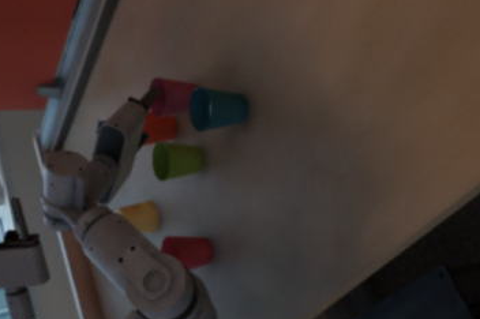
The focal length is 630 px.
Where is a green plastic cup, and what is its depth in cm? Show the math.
Pixel: (182, 157)
Endpoints: (153, 161), (204, 161)
Apparent size = 204 - 153 = 51 px
Real size ≈ 10.4 cm
Depth = focal length * real size / apparent size = 630 * 10.4 / 51 = 128.5 cm
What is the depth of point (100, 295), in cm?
180.6
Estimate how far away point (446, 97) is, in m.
0.731
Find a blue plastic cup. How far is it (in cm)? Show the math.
Pixel: (222, 113)
Endpoints: (189, 109), (248, 109)
Apparent size = 248 - 189 = 59 px
Real size ≈ 10.3 cm
Depth = focal length * real size / apparent size = 630 * 10.3 / 59 = 110.0 cm
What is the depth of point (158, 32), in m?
1.349
